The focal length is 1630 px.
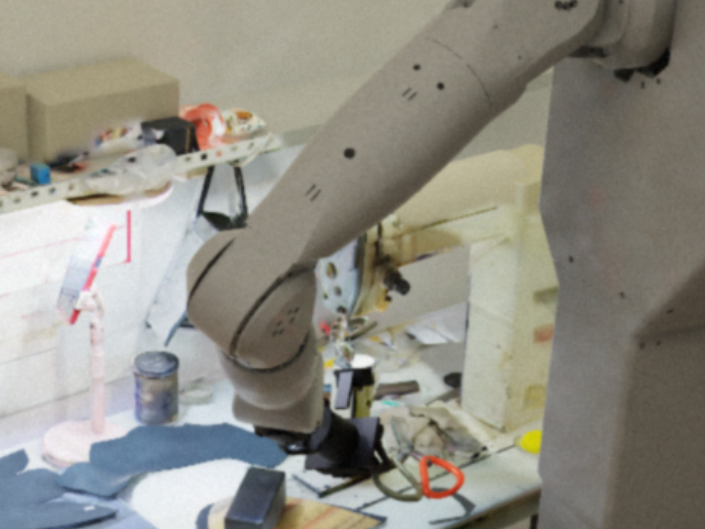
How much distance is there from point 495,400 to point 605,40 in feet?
2.90

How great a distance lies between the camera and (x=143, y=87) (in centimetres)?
215.4

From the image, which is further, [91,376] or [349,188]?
[91,376]

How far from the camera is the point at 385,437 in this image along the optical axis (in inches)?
94.12

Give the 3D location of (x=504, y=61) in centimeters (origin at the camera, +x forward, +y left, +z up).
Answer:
(158.9, -14.7, 19.8)

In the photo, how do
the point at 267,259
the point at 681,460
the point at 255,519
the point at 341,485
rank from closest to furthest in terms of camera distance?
the point at 267,259, the point at 681,460, the point at 255,519, the point at 341,485

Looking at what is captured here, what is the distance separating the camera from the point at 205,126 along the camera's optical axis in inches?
88.19

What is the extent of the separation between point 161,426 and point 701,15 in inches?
43.34

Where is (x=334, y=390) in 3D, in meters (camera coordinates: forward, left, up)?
(2.274, 0.025, -0.175)

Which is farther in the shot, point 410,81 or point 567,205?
point 567,205

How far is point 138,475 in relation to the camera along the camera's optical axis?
2279 millimetres

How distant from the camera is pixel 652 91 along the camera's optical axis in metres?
1.72

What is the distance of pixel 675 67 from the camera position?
5.508 ft

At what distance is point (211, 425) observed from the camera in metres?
2.41

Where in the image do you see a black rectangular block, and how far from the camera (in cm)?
[258,488], 217.9 cm

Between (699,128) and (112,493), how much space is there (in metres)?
0.98

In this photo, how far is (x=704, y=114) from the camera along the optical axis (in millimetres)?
1647

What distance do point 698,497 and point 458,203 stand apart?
0.53 meters
